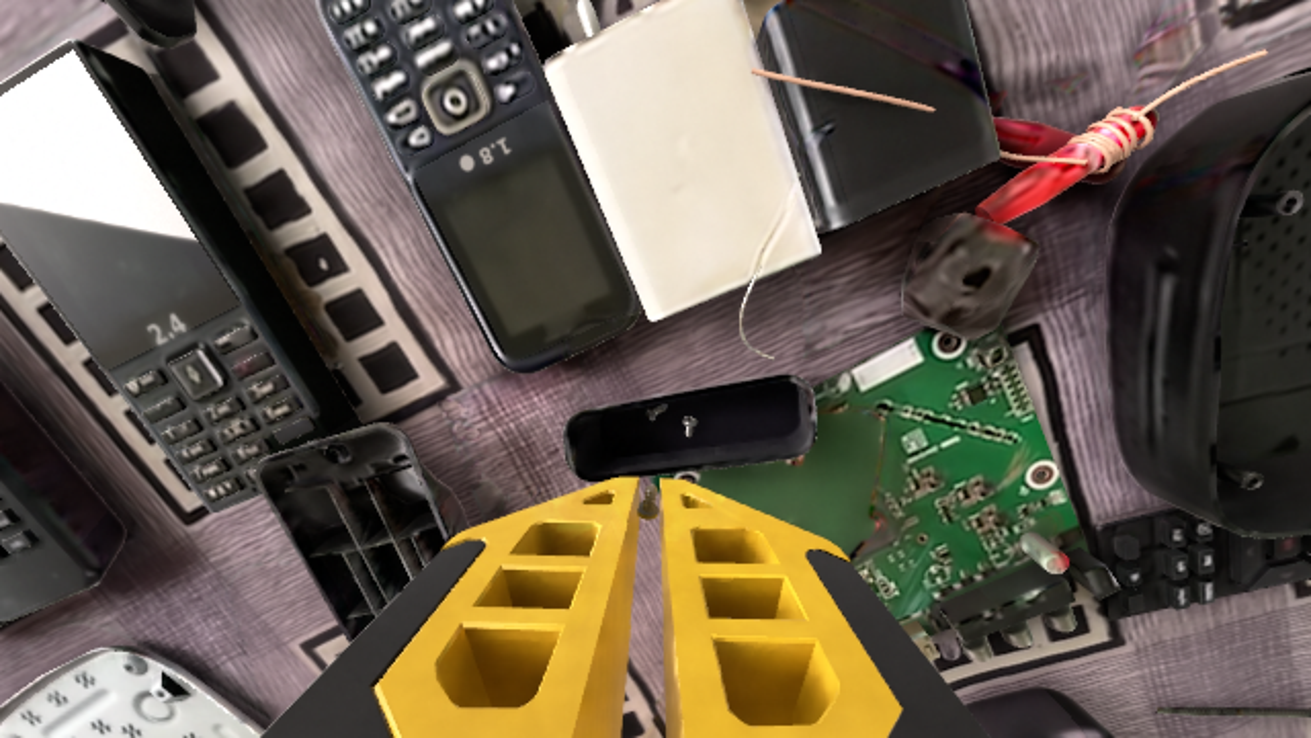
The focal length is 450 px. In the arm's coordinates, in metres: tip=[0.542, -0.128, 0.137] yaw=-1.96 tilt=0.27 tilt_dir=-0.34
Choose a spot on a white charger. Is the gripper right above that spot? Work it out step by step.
White charger: pixel (642, 91)
Going straight down, the gripper lands at: (656, 403)
Gap right in the image: about -0.003 m
Gap up in the image: about 0.087 m
Image right, in the arm's axes = (cos(yaw), sin(yaw)) = (cos(-1.96), sin(-1.96)) = (-0.379, -0.925)
Image up, in the arm's axes = (-sin(yaw), cos(yaw)) = (0.925, -0.379)
Move = gap right * image right + gap up * image up = -0.003 * (-0.379, -0.925) + 0.087 * (0.925, -0.379) = (0.082, -0.030) m
New position = tip + move = (0.542, -0.128) + (0.082, -0.030) = (0.624, -0.158) m
Distance to move = sqrt(0.082^2 + (-0.030)^2) = 0.087 m
Lined up (within 0.02 m)? 0.087 >= 0.02, so no
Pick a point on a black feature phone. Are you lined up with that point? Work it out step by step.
Black feature phone: pixel (195, 357)
Going straight down, the gripper lands at: (656, 403)
Gap right in the image: about -0.141 m
Gap up in the image: about 0.018 m
Image right, in the arm's axes = (cos(yaw), sin(yaw)) = (cos(-1.96), sin(-1.96)) = (-0.379, -0.925)
Image up, in the arm's axes = (-sin(yaw), cos(yaw)) = (0.925, -0.379)
Move = gap right * image right + gap up * image up = -0.141 * (-0.379, -0.925) + 0.018 * (0.925, -0.379) = (0.070, 0.124) m
New position = tip + move = (0.542, -0.128) + (0.070, 0.124) = (0.612, -0.004) m
Distance to move = sqrt(0.070^2 + 0.124^2) = 0.142 m
Lined up (within 0.02 m)? 0.142 >= 0.02, so no
